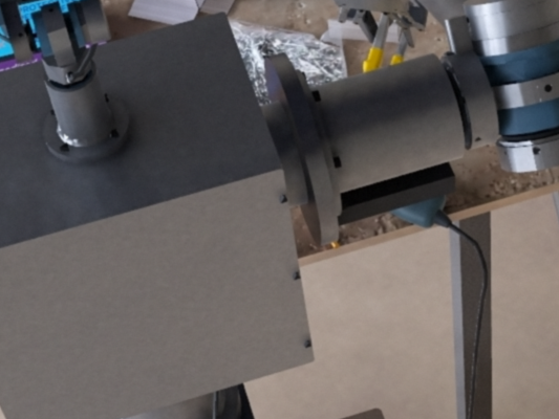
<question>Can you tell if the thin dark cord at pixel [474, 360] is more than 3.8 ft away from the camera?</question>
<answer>yes</answer>
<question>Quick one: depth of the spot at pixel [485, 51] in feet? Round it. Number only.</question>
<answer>4</answer>
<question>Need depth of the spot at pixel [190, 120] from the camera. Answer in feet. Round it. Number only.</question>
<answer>4</answer>
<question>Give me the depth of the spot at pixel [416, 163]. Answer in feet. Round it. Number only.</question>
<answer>4</answer>
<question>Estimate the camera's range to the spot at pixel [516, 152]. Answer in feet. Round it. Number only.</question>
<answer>4</answer>
